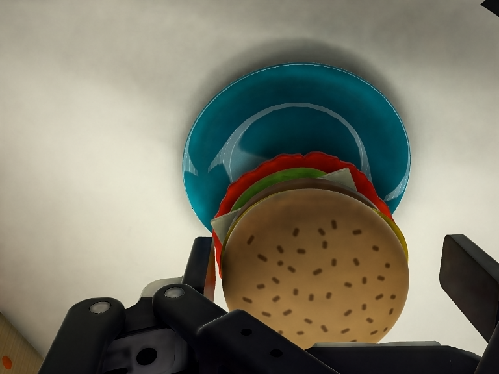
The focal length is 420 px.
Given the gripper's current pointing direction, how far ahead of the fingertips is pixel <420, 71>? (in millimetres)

21mm

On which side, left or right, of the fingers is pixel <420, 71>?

right

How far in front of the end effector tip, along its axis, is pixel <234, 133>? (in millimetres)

23mm

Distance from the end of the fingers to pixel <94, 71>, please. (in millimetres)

116mm

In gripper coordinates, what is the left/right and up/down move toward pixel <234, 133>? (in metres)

0.036m to the left and 0.042m up

